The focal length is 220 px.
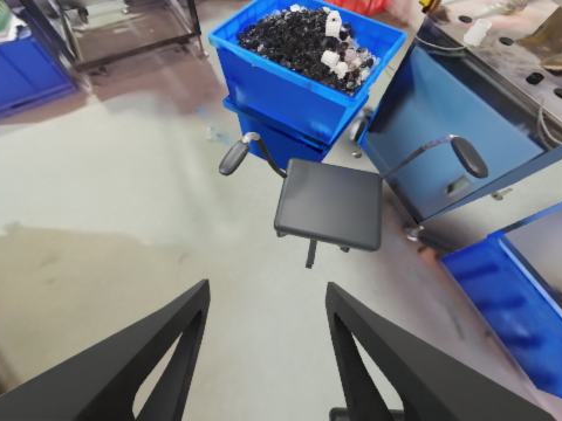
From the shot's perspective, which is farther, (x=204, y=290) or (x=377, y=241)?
(x=377, y=241)

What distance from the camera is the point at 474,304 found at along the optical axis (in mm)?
963

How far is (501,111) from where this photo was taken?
61.9cm

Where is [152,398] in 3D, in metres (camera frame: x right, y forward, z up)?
(-0.047, 0.077, -0.069)

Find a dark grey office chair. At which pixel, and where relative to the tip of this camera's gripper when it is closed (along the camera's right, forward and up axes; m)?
[342, 205], offset (0.194, 0.585, 0.059)

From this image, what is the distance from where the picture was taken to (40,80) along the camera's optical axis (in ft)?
3.88

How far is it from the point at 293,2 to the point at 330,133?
561 mm

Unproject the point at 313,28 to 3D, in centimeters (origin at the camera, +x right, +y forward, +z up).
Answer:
(9.7, 70.8, 58.4)

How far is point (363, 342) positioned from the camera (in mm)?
75

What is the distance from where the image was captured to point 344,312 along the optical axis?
0.295 feet

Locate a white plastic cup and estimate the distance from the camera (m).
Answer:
[480, 32], 0.613 m

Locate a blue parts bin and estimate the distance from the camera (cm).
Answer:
(281,94), 74.9 cm

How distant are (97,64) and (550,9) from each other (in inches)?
81.25

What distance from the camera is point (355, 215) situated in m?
0.69

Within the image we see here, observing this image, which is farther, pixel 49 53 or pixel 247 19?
pixel 49 53

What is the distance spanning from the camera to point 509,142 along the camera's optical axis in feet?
2.06

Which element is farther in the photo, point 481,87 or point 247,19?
point 247,19

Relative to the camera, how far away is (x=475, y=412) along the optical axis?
0.04 meters

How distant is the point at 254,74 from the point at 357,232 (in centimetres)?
62.0
